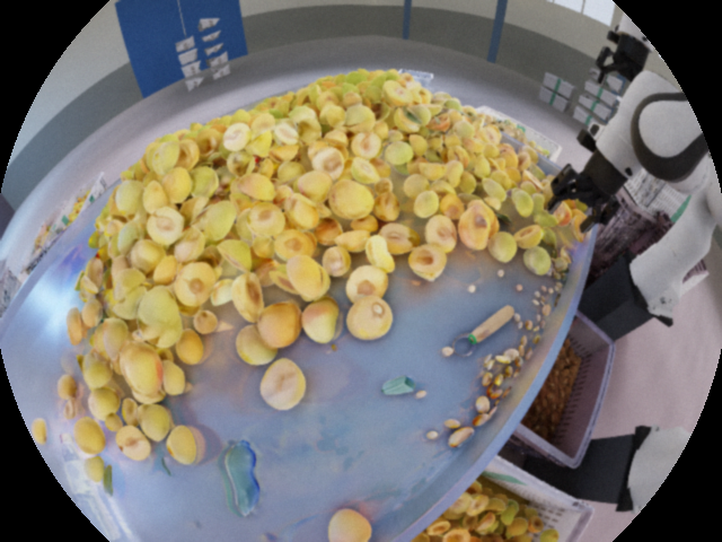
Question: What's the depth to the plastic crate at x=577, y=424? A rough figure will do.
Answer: Looks like 37cm.

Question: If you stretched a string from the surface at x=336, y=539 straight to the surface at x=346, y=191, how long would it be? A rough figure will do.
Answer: Just about 46cm.

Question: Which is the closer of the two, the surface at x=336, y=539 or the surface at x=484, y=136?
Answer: Going with the surface at x=336, y=539.

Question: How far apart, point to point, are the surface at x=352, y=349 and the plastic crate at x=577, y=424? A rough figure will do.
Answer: About 58cm, straight-line.

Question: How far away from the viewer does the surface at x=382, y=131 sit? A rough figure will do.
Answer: Roughly 48cm.

